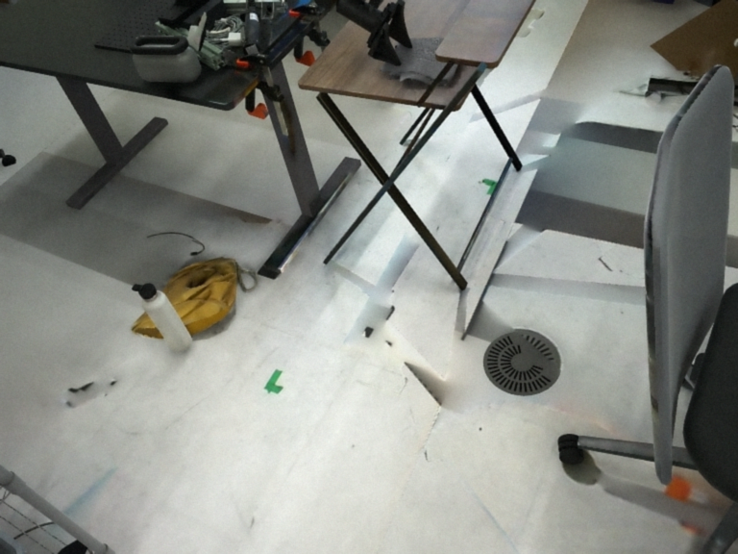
[request] Range to the office chair near column 701, row 223? (Unit: meters) No need to be exact. Return JSON.
[reply] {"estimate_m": 1.2}
[request] What's the z-distance of the yellow bag near column 212, row 287 from the camera? (Unit: meters) No need to be exact. Return JSON.
[reply] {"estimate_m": 2.2}
[request] How far from the camera would you say the white bottle near column 167, row 313 is? (Unit: meters) No need to be exact. Return JSON.
[reply] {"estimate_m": 2.0}
[request] i need the depth for the spot at column 233, row 289
(Unit: meters) No need to be exact. Return JSON.
[reply] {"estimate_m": 2.2}
[request] farther from camera: the spot at column 82, row 264 than the spot at column 231, row 39? Return JSON.
[reply] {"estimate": true}
[request] Is it the spot at column 379, row 88 or the spot at column 13, row 393 that's farther from the camera? Return JSON.
[reply] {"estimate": "spot at column 13, row 393"}
